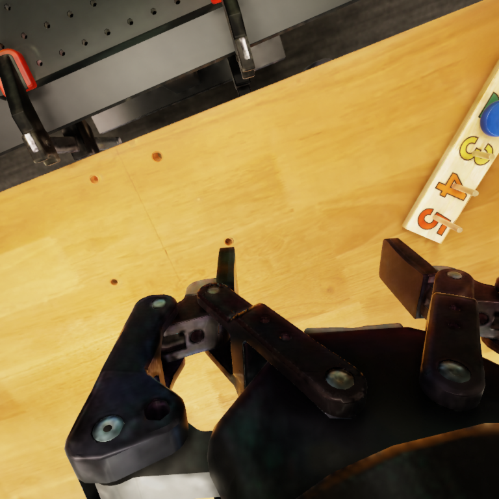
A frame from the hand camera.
Is the wooden peg holder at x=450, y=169 still farther away than 50 cm along the line the tool tip is pointing?
(A) Yes
(B) No
Answer: (B) No
the point at x=172, y=230 less than 40 cm from the end effector fingertips
(A) Yes
(B) No
Answer: (A) Yes
Next target the point at x=180, y=272: what gripper-frame move gets the fingertips there?
(A) right 10.6 cm / up 13.4 cm / forward 23.8 cm
(B) left 10.6 cm / up 13.4 cm / forward 23.8 cm
(C) right 10.6 cm / down 13.4 cm / forward 23.8 cm
(D) left 10.6 cm / down 13.4 cm / forward 23.8 cm
Answer: (D) left 10.6 cm / down 13.4 cm / forward 23.8 cm
How much farther forward along the gripper's pointing direction is the point at x=67, y=354 than the fingertips?
(A) 36.9 cm
(B) 23.1 cm
Answer: (B) 23.1 cm
Looking at the image, how far left or right of the fingertips is the wooden peg holder?
(A) right 21.8 cm
(B) left 21.8 cm
Answer: (A) right 21.8 cm
Compute the lateral displacement of the point at x=67, y=354 from the center of the fingertips.
(A) left 27.3 cm
(B) right 27.3 cm
Answer: (A) left 27.3 cm
